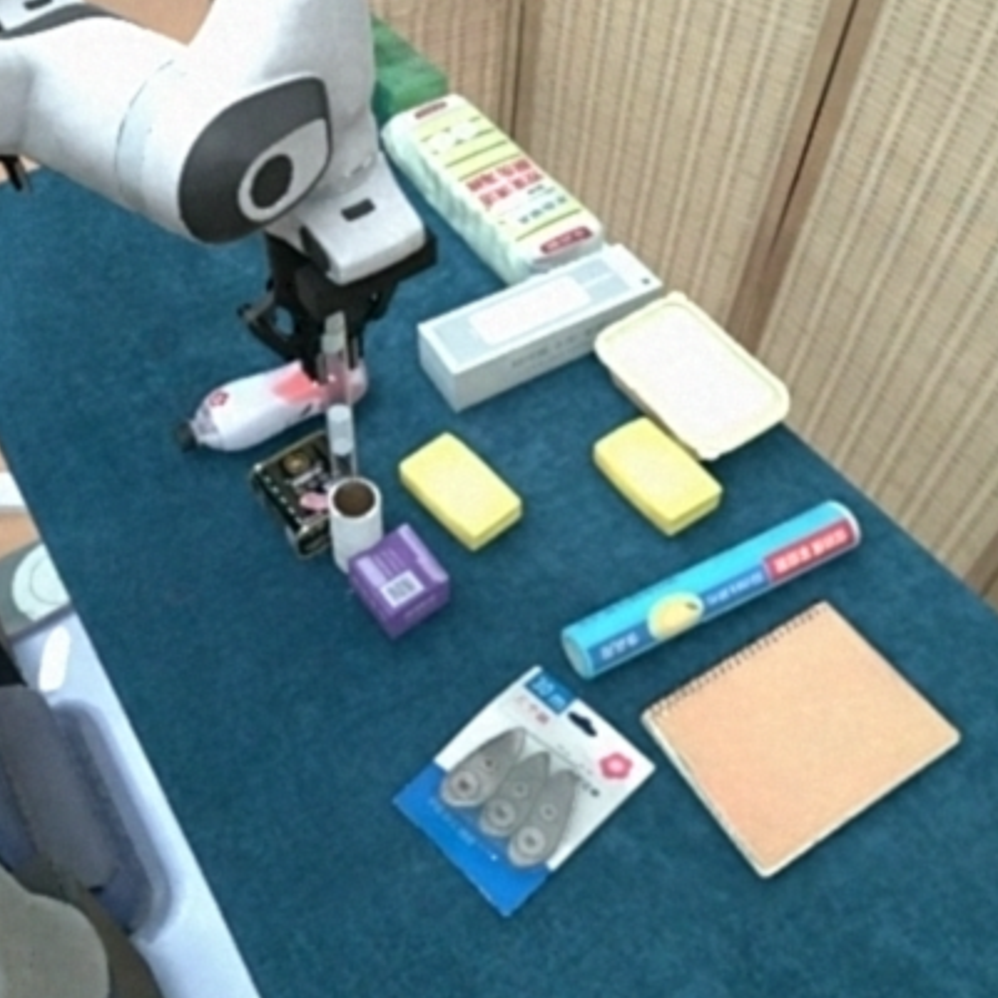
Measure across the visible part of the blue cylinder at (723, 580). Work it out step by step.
Actual span ≈ 29.6 cm
Endpoints: (567, 657), (853, 517)
Span in the image = √((853 − 567)² + (657 − 517)²) = 318 px
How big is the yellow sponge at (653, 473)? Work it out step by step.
Actual span ≈ 11.6 cm
Endpoints: (613, 433), (700, 520)
Span in the image = √((700 − 613)² + (520 − 433)²) = 123 px
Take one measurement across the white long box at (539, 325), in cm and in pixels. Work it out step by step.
Actual span ≈ 27.0 cm
Endpoints: (426, 373), (654, 278)
Span in the image = √((654 − 426)² + (373 − 278)²) = 247 px
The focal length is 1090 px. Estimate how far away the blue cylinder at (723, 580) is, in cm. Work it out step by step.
Depth = focal length × actual span / span in the image = 1090 × 29.6 / 318 = 101.5 cm
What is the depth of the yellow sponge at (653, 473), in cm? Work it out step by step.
Depth = focal length × actual span / span in the image = 1090 × 11.6 / 123 = 102.8 cm
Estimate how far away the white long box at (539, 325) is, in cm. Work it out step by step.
Depth = focal length × actual span / span in the image = 1090 × 27.0 / 247 = 119.1 cm
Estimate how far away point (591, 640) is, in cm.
93.8
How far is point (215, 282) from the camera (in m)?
1.316
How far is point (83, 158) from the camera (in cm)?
59.4
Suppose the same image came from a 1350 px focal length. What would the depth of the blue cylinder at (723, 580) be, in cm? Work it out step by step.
Depth = focal length × actual span / span in the image = 1350 × 29.6 / 318 = 125.7 cm
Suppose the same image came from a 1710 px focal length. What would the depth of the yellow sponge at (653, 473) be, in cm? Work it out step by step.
Depth = focal length × actual span / span in the image = 1710 × 11.6 / 123 = 161.3 cm
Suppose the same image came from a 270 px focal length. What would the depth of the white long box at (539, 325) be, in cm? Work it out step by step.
Depth = focal length × actual span / span in the image = 270 × 27.0 / 247 = 29.5 cm
